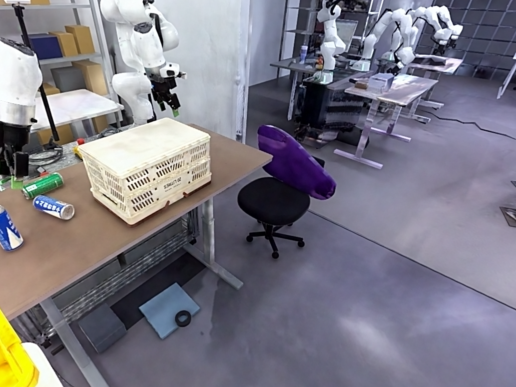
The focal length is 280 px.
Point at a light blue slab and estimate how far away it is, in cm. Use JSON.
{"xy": [173, 303], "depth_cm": 165.9}
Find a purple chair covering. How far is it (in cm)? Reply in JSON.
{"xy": [272, 141], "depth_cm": 180.5}
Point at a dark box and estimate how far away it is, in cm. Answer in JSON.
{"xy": [102, 328], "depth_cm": 146.8}
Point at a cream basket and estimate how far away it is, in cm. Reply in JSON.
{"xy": [166, 145], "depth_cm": 94.1}
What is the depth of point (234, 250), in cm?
203.5
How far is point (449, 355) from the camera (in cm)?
148.0
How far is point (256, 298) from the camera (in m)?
1.722
